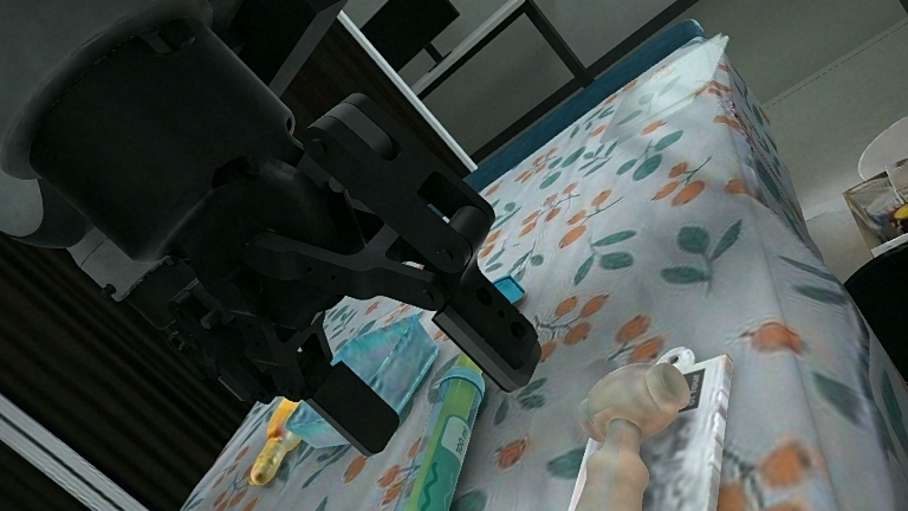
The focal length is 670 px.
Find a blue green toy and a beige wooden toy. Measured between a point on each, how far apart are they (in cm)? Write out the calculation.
Blue green toy: at (455, 388), depth ≈ 45.8 cm
Beige wooden toy: at (653, 394), depth ≈ 29.7 cm
Offset in the image plane ≈ 9.1 cm
Depth offset = 45.8 - 29.7 = 16.1 cm
Distance = sqrt(offset in the image plane^2 + depth offset^2) = sqrt(9.1^2 + 16.1^2) = 18.5 cm
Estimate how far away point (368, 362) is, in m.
0.70
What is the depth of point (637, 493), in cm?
27.3
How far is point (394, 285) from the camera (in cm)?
21.1
